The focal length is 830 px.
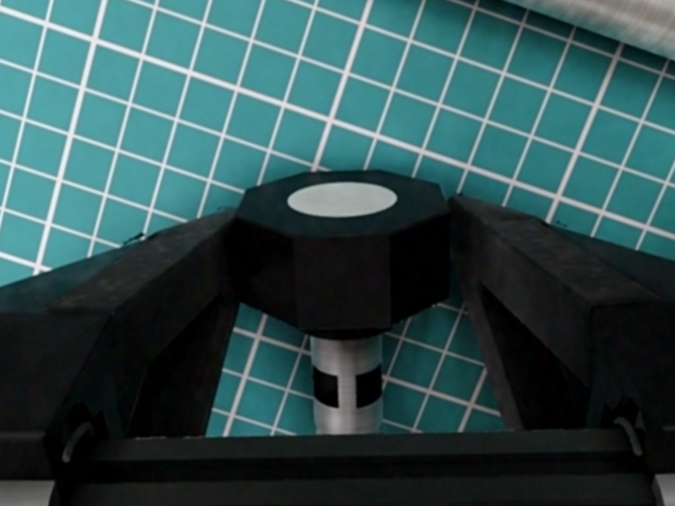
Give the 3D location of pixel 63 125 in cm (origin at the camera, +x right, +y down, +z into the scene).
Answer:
(-5.7, -2.6, 17.0)

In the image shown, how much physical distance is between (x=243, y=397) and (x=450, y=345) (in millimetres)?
48

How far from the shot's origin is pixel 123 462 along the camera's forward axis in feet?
0.294

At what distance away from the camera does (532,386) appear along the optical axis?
0.135 m

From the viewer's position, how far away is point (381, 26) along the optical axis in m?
0.164

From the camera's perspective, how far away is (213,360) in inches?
5.70

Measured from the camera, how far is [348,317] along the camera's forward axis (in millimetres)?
140

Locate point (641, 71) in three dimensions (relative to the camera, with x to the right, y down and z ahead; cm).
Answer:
(6.1, -3.6, 16.6)

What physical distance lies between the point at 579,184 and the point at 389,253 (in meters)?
0.057

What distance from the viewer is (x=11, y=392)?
0.085m

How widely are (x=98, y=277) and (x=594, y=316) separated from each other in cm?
6.4

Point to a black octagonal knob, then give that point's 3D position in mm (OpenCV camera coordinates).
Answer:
[377,222], at (7, -5, 140)

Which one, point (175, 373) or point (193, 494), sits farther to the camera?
point (175, 373)

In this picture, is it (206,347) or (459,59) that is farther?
(459,59)

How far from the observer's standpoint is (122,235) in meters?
0.176

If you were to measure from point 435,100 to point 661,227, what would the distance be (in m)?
0.055

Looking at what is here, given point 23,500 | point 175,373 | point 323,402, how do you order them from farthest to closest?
point 323,402, point 175,373, point 23,500

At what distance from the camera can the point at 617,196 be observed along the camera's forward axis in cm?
17.3
